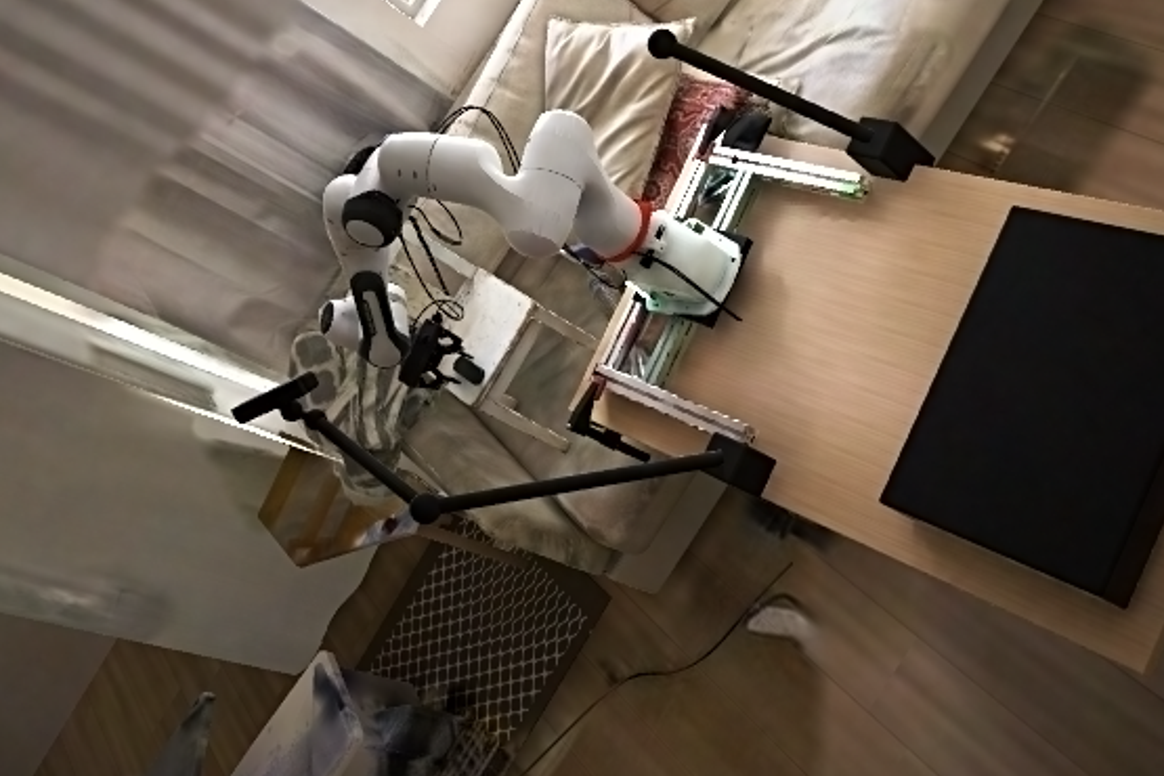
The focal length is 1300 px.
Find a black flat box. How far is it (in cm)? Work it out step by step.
Location: (1118, 334)
Edges: (1001, 557), (1144, 231)
Apparent size = √((1144 − 1001)² + (557 − 231)²) = 356 px
Real size ≈ 48.1 cm
Distance from the camera = focal length × real size / apparent size = 1300 × 48.1 / 356 = 175.6 cm
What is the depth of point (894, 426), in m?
2.017
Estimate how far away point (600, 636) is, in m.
3.260
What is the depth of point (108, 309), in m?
3.200
